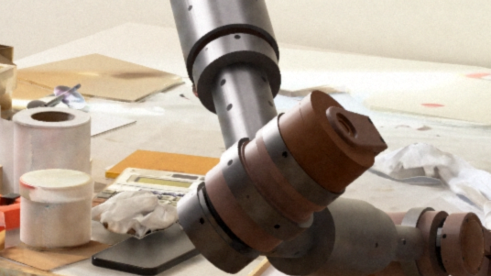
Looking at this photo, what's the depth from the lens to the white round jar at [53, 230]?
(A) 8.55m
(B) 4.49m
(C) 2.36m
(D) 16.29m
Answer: C
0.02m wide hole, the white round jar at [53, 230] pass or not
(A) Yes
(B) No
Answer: B
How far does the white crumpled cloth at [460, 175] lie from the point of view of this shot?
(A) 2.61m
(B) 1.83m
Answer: A
